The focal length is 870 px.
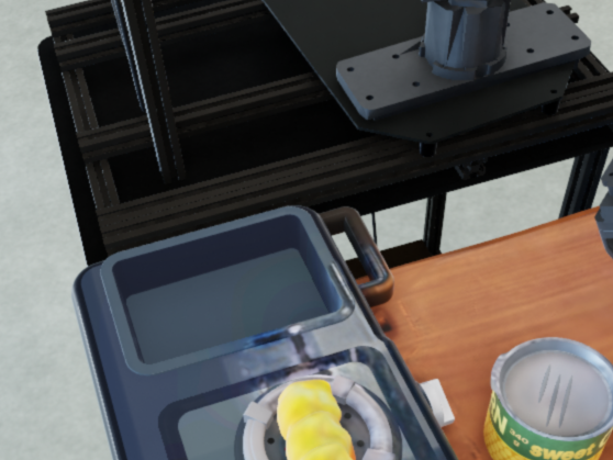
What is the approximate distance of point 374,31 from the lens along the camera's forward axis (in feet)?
2.64

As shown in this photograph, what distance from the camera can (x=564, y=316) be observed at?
586 mm

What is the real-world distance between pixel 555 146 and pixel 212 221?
0.993 ft

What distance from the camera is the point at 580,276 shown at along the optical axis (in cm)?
60.9

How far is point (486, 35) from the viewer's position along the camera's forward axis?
2.330 feet

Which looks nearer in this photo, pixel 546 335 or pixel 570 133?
pixel 546 335

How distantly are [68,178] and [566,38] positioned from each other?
437 millimetres

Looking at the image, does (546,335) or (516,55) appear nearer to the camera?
(546,335)

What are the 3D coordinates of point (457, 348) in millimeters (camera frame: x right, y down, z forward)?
(97, 77, 571)

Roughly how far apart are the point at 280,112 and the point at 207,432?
0.38m

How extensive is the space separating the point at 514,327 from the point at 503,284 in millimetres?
37

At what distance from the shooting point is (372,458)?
46.1cm

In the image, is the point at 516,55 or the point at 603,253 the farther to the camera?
the point at 516,55

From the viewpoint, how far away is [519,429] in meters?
0.47

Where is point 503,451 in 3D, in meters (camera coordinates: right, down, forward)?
(0.112, 0.127, 0.498)

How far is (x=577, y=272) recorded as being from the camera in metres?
0.61

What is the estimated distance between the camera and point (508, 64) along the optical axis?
0.74 m
